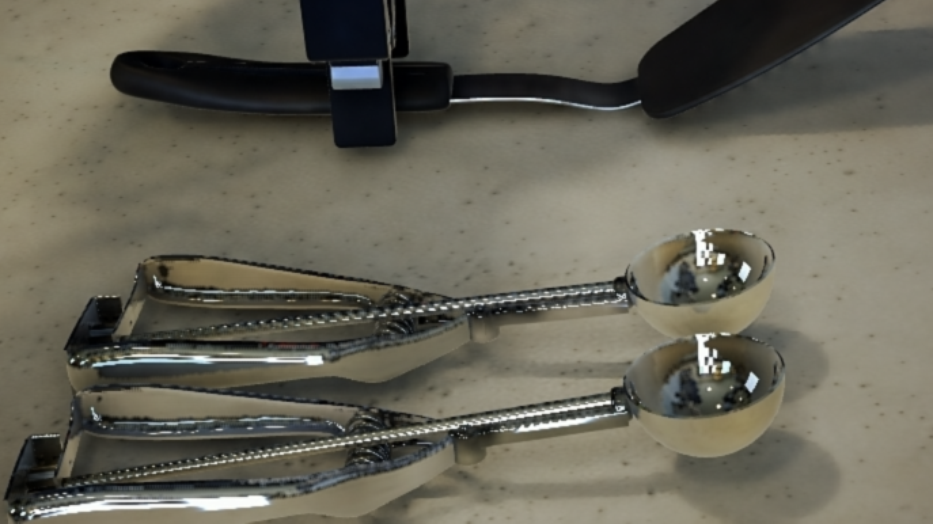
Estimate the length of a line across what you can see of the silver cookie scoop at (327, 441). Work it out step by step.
True size ≈ 20.6 cm
Edge pixels: (13, 468), (780, 404)
Apparent size = sqrt((780 - 13)^2 + (468 - 404)^2) = 770 px
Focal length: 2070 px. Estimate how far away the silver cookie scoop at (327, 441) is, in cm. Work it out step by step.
Distance = focal length * true size / apparent size = 2070 * 20.6 / 770 = 55.4 cm
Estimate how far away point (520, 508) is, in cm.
54.7
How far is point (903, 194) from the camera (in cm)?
68.1
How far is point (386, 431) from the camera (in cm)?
54.2
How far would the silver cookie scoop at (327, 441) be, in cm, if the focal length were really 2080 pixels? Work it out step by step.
Distance = focal length * true size / apparent size = 2080 * 20.6 / 770 = 55.6 cm
